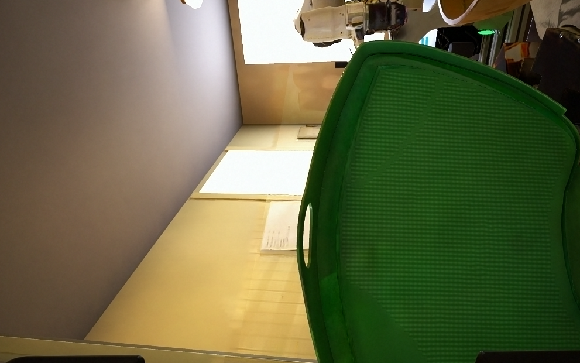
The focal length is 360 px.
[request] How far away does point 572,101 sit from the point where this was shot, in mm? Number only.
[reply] 344
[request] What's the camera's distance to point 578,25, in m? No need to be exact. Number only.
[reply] 0.35
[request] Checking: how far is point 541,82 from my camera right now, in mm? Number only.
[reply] 378
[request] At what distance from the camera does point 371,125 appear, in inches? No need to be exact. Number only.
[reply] 10
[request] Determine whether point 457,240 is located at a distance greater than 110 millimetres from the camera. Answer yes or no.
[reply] Yes
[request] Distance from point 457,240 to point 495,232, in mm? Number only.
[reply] 27
